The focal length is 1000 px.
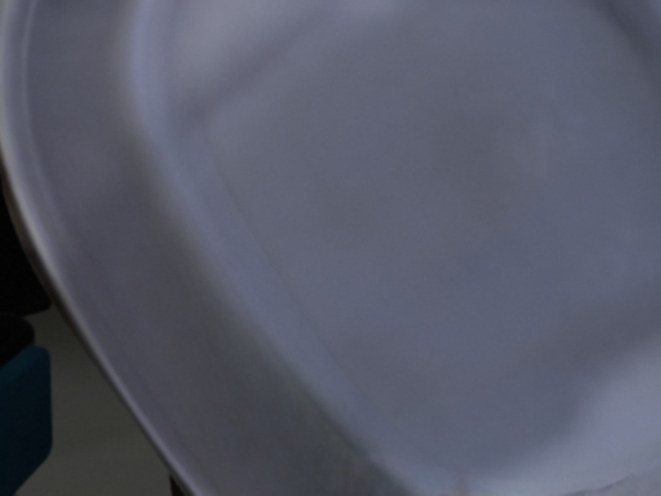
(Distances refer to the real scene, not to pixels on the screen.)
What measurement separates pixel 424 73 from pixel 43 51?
0.081m

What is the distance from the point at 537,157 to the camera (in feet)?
0.703

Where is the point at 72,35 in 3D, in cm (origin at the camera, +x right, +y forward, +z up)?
(-4.5, 17.2, 3.7)

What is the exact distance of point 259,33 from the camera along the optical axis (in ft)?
0.675

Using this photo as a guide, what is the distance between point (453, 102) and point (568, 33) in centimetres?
2.7

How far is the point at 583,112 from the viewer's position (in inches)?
8.32

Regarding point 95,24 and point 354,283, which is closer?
point 95,24

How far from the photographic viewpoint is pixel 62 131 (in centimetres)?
17.3

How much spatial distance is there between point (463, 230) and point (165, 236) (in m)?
0.065

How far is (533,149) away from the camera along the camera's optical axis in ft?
0.701

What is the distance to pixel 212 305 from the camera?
0.676ft

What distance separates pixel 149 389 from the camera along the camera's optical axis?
177mm

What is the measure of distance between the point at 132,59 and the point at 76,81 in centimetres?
2.2

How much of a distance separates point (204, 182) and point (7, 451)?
0.078 meters

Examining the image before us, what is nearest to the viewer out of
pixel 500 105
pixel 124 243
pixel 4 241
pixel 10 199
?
pixel 10 199

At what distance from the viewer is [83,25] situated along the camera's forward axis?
0.174 m

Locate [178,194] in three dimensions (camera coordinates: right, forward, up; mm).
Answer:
(-32, 209, 11)

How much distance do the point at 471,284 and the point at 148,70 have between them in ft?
0.277

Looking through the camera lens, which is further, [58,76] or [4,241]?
[4,241]

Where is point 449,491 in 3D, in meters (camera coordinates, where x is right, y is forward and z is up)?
(0.028, 0.238, -0.058)

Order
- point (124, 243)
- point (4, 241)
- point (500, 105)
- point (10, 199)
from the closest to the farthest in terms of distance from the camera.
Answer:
1. point (10, 199)
2. point (124, 243)
3. point (500, 105)
4. point (4, 241)

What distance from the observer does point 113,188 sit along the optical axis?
18.7 cm

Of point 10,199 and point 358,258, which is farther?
point 358,258
